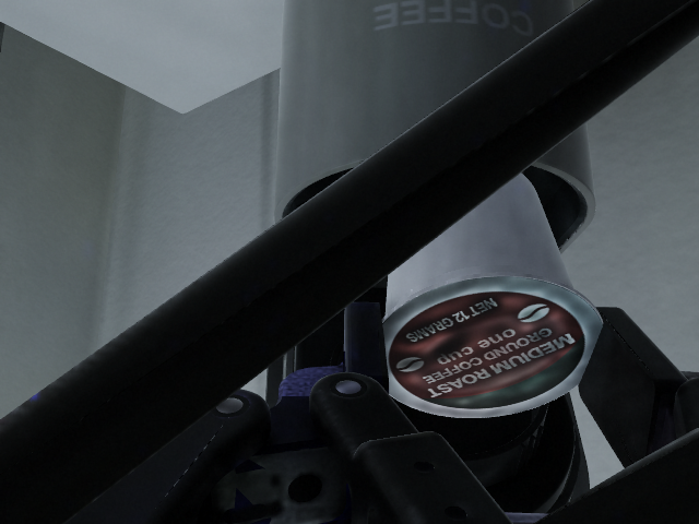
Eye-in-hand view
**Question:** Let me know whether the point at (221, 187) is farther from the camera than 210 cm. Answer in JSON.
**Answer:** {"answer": false}

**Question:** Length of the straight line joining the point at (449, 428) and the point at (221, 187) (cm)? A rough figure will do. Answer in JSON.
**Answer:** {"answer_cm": 79}

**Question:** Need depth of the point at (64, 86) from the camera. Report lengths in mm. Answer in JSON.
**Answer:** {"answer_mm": 1109}

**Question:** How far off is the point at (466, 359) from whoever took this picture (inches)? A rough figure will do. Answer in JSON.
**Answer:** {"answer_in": 6}

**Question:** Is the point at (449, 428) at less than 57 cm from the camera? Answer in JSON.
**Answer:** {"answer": true}

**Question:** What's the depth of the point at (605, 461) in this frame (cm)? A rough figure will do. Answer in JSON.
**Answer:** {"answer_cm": 61}

